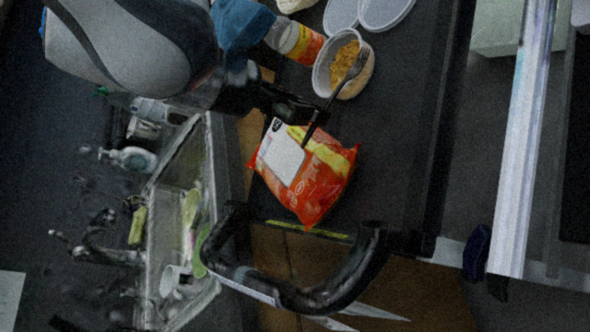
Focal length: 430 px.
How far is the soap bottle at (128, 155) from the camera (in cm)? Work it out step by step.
True size ≈ 7.3 cm
Edge pixels: (125, 169), (130, 146)
Size in the image = √((130 − 125)² + (169 − 146)²) = 24 px
Depth = focal length × true size ÷ size in the image = 430 × 7.3 ÷ 24 = 130.8 cm
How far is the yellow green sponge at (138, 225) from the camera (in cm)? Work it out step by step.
True size ≈ 12.2 cm
Edge pixels: (135, 248), (142, 206)
Size in the image = √((142 − 135)² + (248 − 206)²) = 43 px
Depth = focal length × true size ÷ size in the image = 430 × 12.2 ÷ 43 = 122.0 cm
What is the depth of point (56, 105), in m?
1.52
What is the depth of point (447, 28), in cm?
57.8
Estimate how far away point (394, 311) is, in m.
1.03
